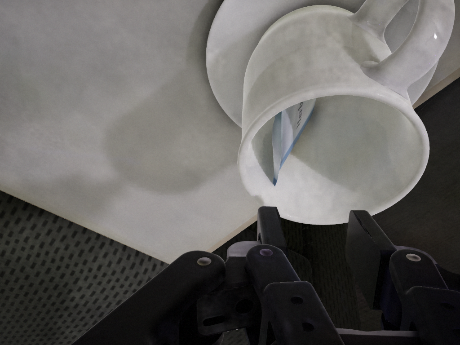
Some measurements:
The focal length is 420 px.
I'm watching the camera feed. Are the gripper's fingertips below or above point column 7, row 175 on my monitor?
Below
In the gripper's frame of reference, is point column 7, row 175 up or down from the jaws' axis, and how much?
4.3 centimetres down
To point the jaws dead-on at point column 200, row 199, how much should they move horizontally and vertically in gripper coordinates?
6.3 centimetres to the left and 6.6 centimetres down
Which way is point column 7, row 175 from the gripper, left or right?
Left
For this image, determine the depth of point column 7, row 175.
37.1 centimetres
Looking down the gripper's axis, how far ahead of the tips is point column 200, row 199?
19.6 centimetres
